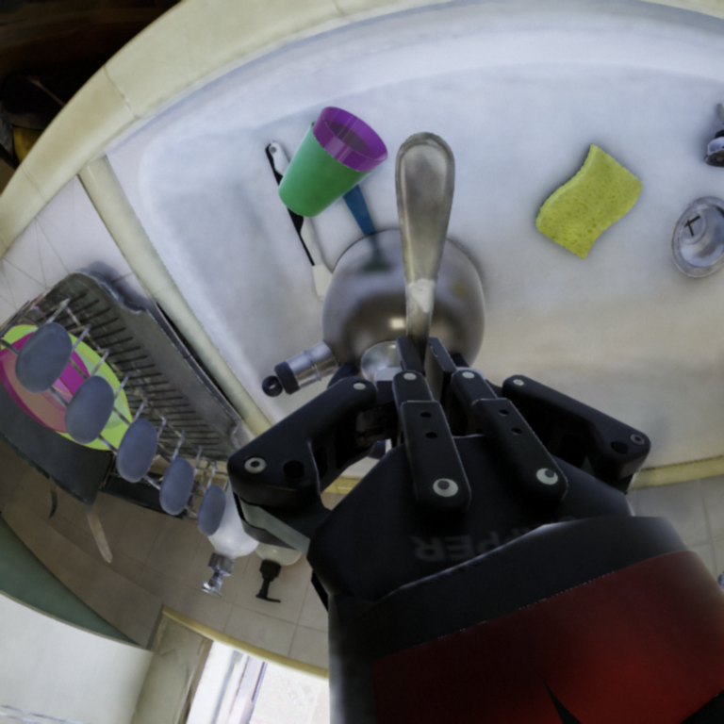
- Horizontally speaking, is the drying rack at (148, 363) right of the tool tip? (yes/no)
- no
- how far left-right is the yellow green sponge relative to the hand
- Roughly 22.0 centimeters right.
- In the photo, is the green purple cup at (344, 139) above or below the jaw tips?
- In the photo, the green purple cup at (344, 139) is above the jaw tips.
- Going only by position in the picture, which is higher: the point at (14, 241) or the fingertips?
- In the picture, the point at (14, 241) appears higher than the fingertips.
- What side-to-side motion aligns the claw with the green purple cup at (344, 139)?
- 3.2 centimeters left to line up with the green purple cup at (344, 139).
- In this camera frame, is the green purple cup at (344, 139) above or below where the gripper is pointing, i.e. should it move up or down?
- The gripper should go up.
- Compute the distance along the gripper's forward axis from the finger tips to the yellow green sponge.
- 17.8 centimeters or so.
